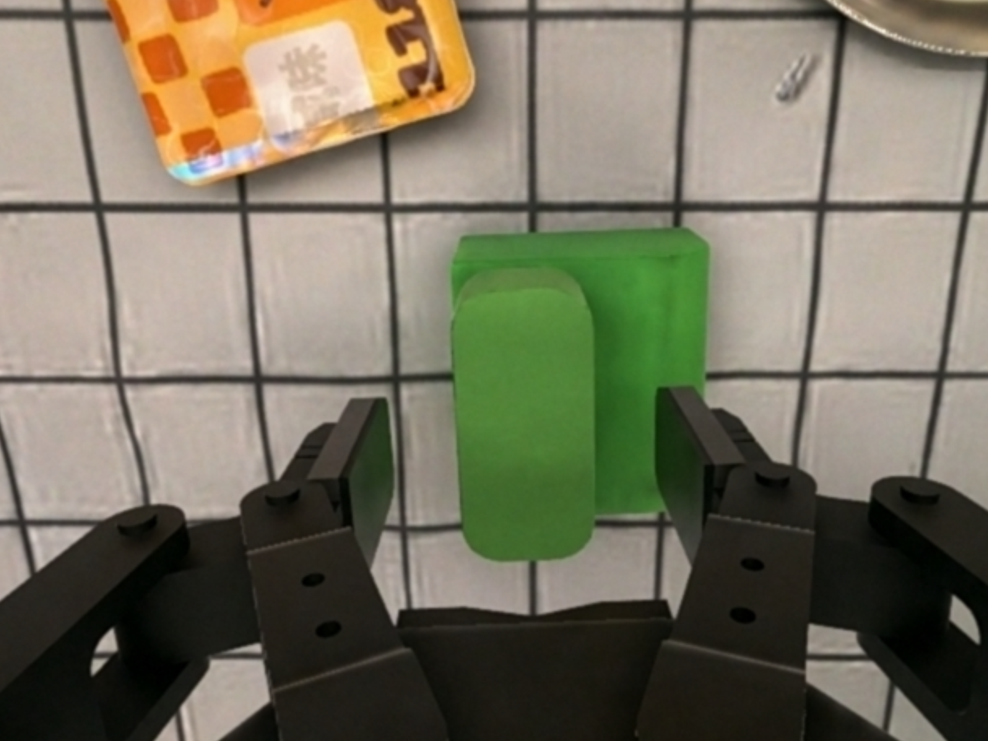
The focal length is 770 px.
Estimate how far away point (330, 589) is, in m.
0.081
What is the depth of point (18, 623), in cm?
8.6
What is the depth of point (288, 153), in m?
0.178
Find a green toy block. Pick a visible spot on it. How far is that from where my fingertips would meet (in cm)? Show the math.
Where the fingertips would meet: at (523, 442), depth: about 15.4 cm
Green toy block: at (561, 426), depth: about 15.9 cm
Forward = object depth - fingertip depth = 15.9 - 15.4 = 0.5 cm
Right of the fingertips: about 0.8 cm
Down from the fingertips: about -0.2 cm
Straight-line distance = sqrt(forward^2 + right^2 + down^2) = sqrt(0.5^2 + 0.8^2 + (-0.2)^2) = 1.0 cm
